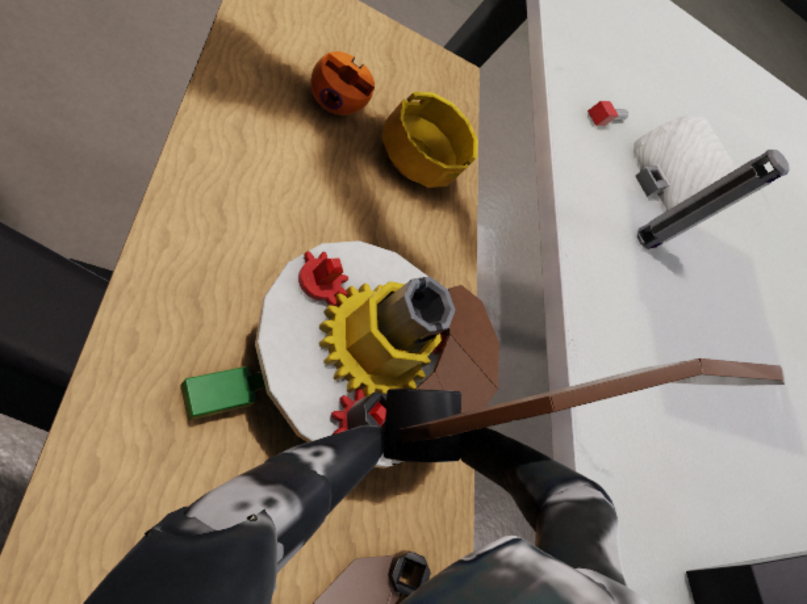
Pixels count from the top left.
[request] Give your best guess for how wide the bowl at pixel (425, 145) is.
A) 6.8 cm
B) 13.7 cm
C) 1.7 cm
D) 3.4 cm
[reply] A)
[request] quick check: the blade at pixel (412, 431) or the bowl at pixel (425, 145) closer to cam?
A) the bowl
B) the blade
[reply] B)
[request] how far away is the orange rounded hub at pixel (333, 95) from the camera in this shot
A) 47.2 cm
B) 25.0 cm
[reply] A)
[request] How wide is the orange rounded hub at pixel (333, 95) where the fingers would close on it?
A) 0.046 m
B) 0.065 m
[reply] A)
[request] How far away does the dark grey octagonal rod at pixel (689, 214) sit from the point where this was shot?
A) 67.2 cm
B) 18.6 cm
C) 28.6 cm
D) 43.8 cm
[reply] D)
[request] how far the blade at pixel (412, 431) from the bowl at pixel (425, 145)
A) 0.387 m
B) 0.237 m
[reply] A)
